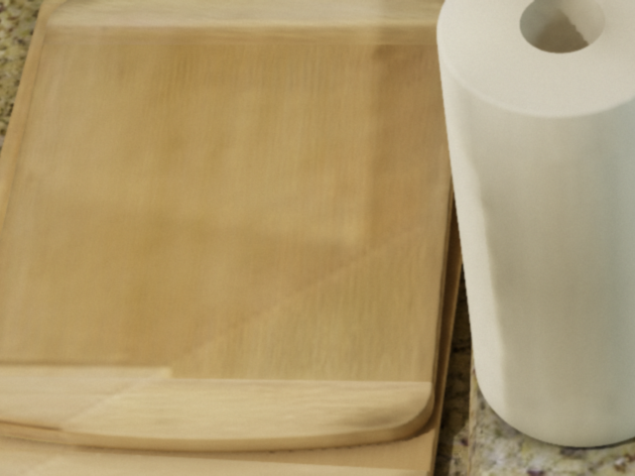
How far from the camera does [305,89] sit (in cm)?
192.6

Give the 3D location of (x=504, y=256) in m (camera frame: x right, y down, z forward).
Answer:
(0.096, 0.009, 1.508)

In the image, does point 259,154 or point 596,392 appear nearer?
point 596,392

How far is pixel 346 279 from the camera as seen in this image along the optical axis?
5.974 ft

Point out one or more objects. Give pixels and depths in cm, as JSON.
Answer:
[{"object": "paper towel roll", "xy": [570, 109], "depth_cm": 140.7}]

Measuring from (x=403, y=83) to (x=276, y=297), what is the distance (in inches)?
7.51

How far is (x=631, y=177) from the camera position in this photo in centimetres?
145.0

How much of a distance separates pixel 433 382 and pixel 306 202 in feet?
0.545

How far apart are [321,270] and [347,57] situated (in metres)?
0.181

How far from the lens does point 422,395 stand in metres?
1.758

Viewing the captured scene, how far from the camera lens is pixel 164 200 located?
187.8 centimetres

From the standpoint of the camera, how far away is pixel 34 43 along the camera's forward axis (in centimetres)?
200.4

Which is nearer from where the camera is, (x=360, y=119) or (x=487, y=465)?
(x=487, y=465)

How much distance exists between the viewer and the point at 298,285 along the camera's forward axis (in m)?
1.822

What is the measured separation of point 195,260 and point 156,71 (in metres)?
0.167

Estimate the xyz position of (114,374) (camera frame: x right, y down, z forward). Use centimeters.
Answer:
(-12.4, 8.3, 179.3)

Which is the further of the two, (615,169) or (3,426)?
(3,426)

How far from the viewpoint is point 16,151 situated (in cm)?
194.3
